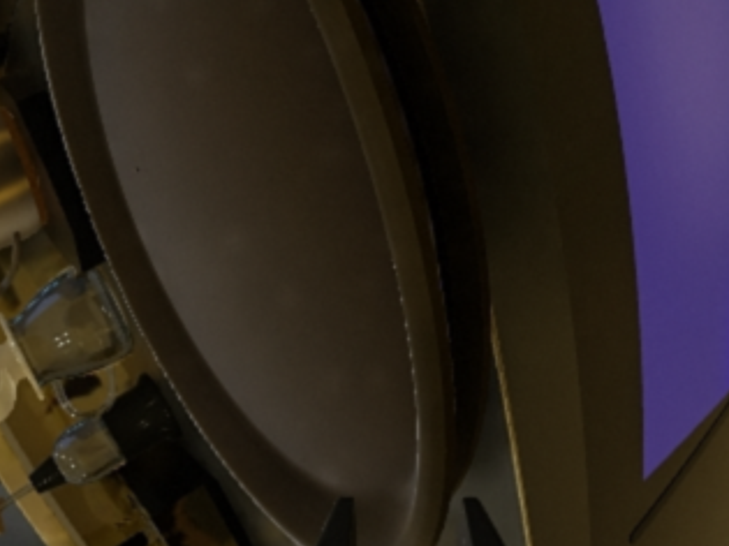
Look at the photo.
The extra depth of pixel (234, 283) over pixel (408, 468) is 6.8 centimetres.
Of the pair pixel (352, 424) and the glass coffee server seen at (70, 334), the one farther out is the glass coffee server seen at (70, 334).
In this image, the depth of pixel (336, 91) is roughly 13.7 centimetres.
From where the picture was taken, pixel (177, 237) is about 30.0 centimetres away.
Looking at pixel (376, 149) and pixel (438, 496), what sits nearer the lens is pixel (376, 149).
